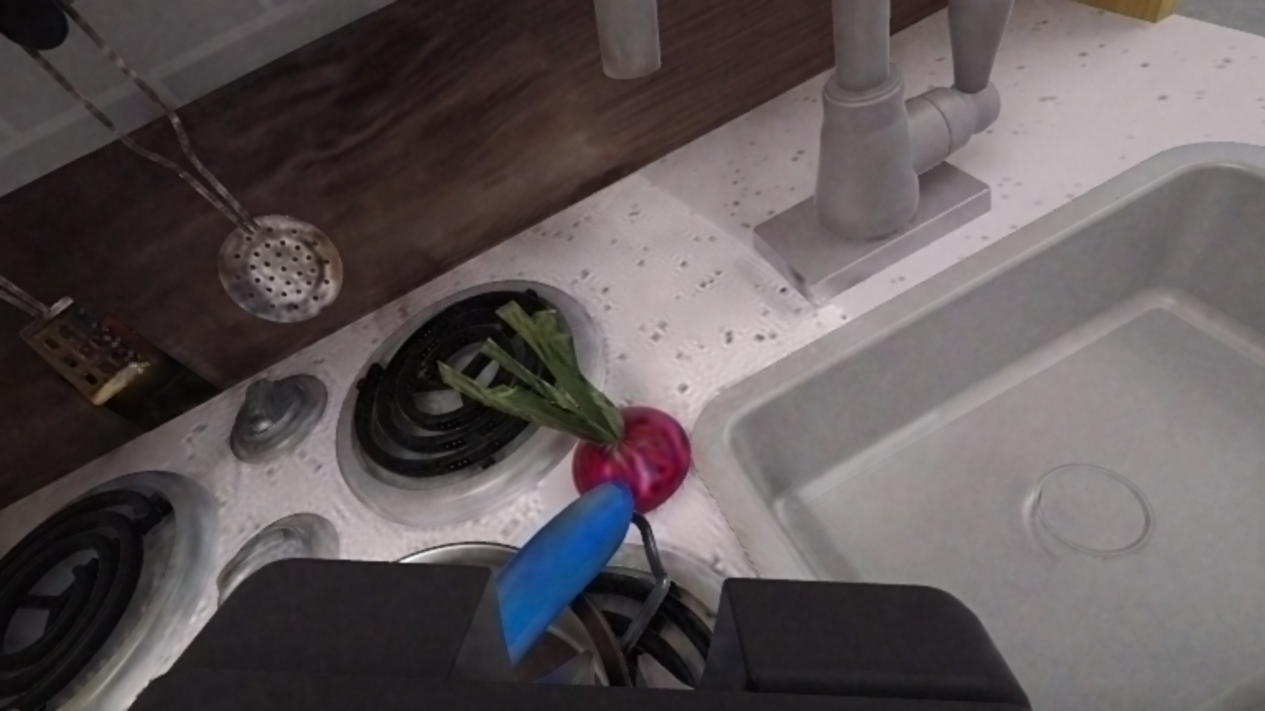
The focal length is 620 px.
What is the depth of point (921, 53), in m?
0.365
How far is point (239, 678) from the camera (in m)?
0.039
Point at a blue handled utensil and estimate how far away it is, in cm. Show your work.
Location: (580, 552)
Edge pixels: (528, 540), (582, 588)
Size in pixels = sqrt((582 - 528)^2 + (588 - 540)^2) = 72 px
Real size ≈ 1.7 cm
Distance from the camera = focal length * real size / size in pixels = 620 * 1.7 / 72 = 14.6 cm
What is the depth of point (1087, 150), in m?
0.279
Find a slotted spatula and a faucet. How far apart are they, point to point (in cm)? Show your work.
Slotted spatula: at (81, 338), depth ≈ 26.7 cm
Faucet: at (860, 35), depth ≈ 21.3 cm
Gap in the image plane ≈ 33.1 cm
Depth gap = 26.7 - 21.3 = 5.4 cm
Total distance = sqrt(gap in the image plane^2 + depth gap^2) = sqrt(33.1^2 + 5.4^2) = 33.5 cm
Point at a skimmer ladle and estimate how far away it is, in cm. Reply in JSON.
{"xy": [259, 305], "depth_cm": 27.2}
